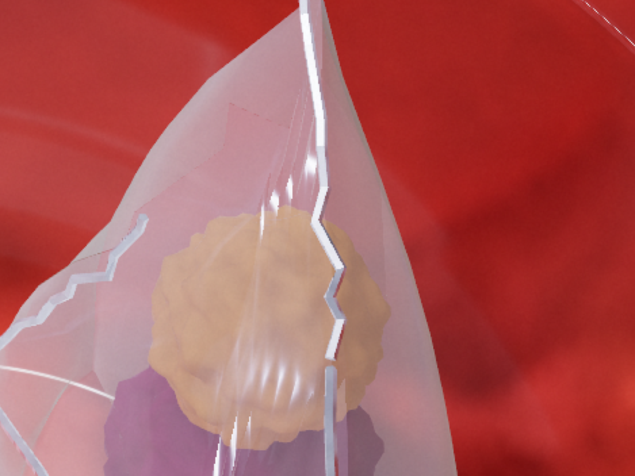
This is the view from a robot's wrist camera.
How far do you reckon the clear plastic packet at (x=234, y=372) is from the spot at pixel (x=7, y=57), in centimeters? 6.1
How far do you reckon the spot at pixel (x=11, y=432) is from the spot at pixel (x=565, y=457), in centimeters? 5.3
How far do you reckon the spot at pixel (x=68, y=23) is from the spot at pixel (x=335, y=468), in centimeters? 6.9
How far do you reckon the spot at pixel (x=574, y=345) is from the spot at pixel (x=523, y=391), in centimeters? 0.8
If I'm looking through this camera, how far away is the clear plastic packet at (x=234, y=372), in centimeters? 9.8
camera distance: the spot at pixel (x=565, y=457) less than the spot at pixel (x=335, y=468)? No.
